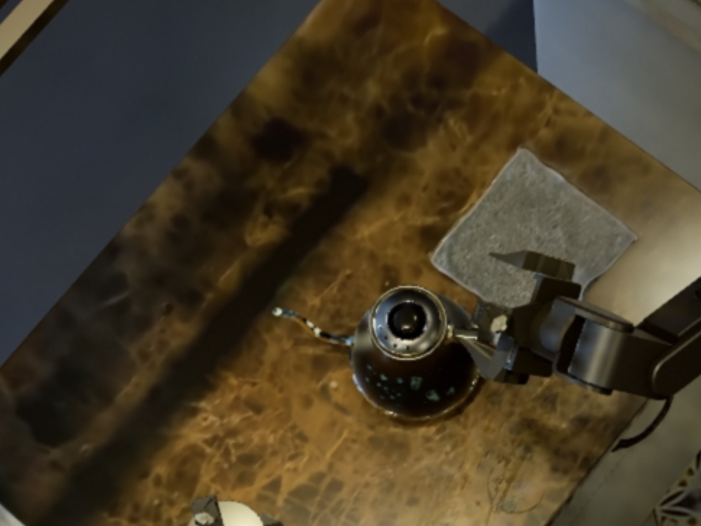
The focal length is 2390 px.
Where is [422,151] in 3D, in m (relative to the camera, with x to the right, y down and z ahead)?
(0.090, -0.139, 2.969)

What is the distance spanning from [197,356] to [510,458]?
1.323 ft

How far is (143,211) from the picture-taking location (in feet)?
9.778

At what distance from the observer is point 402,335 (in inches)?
107.26

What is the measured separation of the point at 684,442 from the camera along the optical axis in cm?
350.4

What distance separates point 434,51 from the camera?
300.8 cm

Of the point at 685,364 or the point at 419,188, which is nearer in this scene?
the point at 685,364

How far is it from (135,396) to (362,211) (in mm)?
359

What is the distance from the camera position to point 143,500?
2.868m

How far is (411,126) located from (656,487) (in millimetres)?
869

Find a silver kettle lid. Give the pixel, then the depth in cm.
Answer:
(421, 325), 272.6 cm

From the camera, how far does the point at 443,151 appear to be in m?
2.967

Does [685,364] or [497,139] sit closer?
[685,364]

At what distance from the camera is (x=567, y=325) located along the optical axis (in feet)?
7.774

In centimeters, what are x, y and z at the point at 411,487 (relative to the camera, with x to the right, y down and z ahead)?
(7.2, 26.7, 284.2)

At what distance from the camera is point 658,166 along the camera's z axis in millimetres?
2933

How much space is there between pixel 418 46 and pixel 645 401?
1.764 ft

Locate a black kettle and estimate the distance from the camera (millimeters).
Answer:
[448,379], 2785 millimeters

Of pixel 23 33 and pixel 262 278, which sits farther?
pixel 262 278
